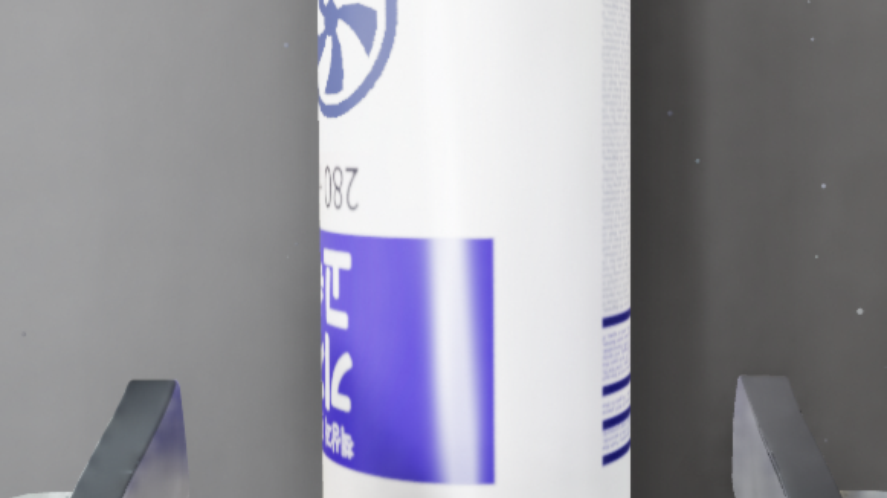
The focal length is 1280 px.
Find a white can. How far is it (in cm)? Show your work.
Location: (467, 353)
Opposite edges: (319, 148), (630, 148)
Apparent size = 630 - 319 = 311 px
Physical size ≈ 5.7 cm
Distance = focal length × physical size / apparent size = 1280 × 5.7 / 311 = 23.5 cm
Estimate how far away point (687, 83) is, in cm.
28.1
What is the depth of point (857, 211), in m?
0.28
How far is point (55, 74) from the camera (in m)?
0.28
